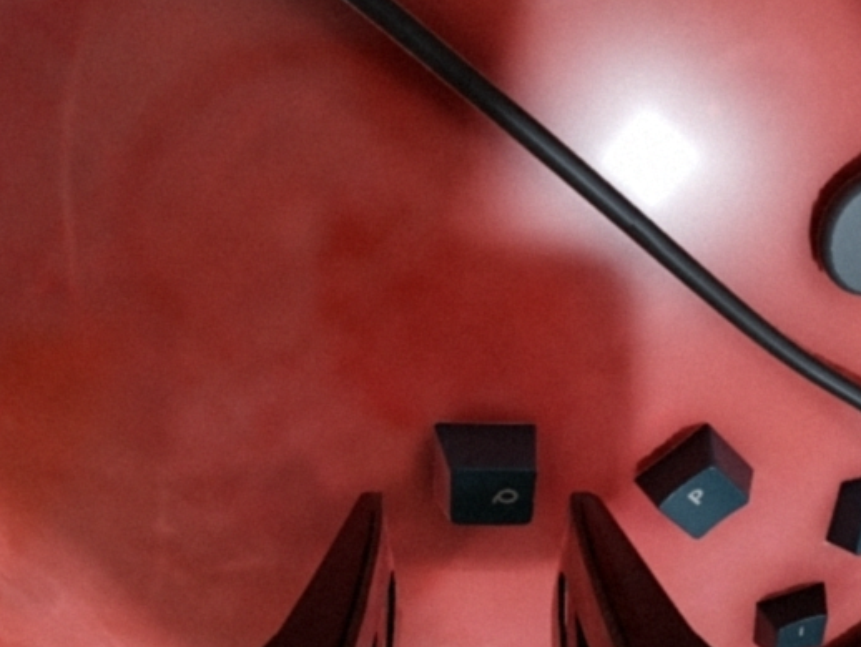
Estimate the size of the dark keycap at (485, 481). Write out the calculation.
Actual span ≈ 1.8 cm
Edges: (485, 422), (485, 525)
Span in pixels = 525 - 422 = 103 px
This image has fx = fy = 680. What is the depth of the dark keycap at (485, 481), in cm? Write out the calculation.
Depth = focal length · actual span / span in pixels = 680 · 1.8 / 103 = 11.9 cm
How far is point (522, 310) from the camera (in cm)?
10.9
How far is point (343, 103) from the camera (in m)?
0.097
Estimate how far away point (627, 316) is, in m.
0.109
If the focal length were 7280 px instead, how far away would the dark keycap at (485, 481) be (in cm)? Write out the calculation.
Depth = focal length · actual span / span in pixels = 7280 · 1.8 / 103 = 127.2 cm
